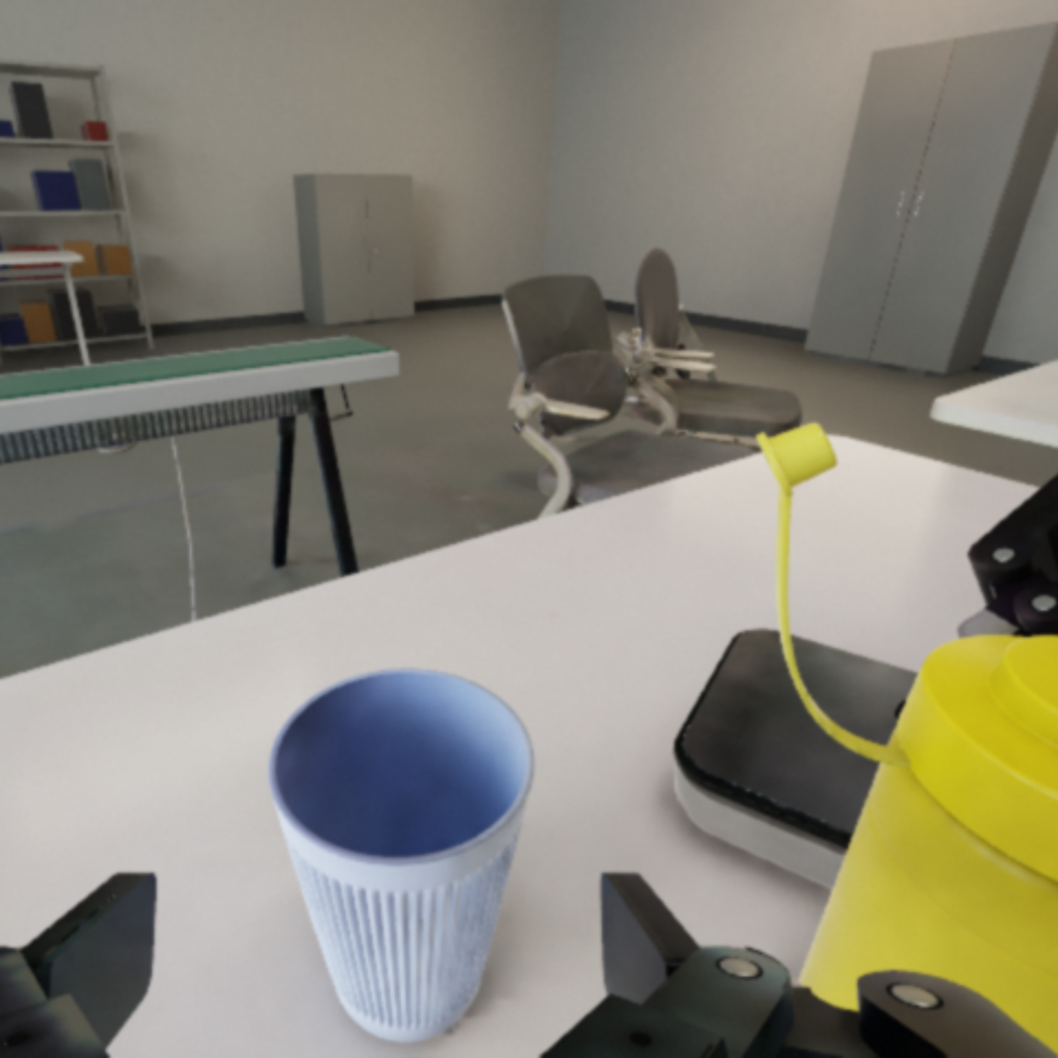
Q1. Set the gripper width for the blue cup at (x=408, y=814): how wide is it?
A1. 7.2 cm

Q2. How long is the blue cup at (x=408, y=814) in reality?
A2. 11.7 cm

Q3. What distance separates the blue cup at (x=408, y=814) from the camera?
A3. 27.0 cm

